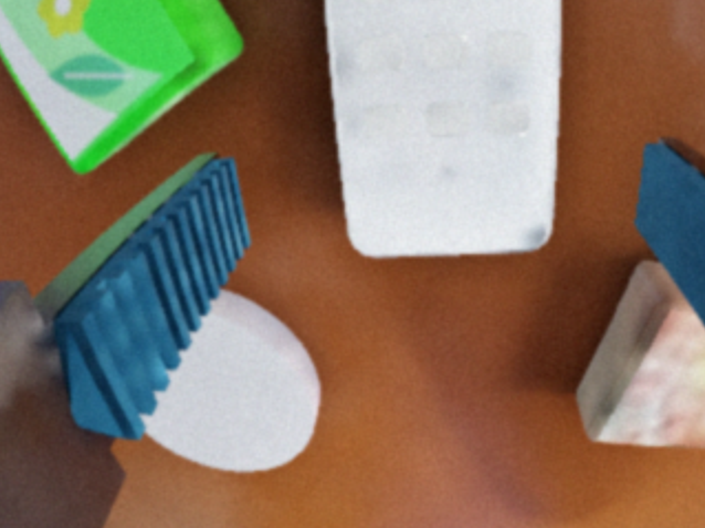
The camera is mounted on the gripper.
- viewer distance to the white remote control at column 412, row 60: 9.4 cm.
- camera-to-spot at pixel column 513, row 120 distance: 9.6 cm.
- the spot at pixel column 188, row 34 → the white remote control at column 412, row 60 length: 4.3 cm.
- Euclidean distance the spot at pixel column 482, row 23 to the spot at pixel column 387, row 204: 4.1 cm.
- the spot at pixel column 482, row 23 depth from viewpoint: 8.8 cm.
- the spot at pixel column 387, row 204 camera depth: 10.9 cm.
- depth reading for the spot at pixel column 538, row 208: 10.4 cm.
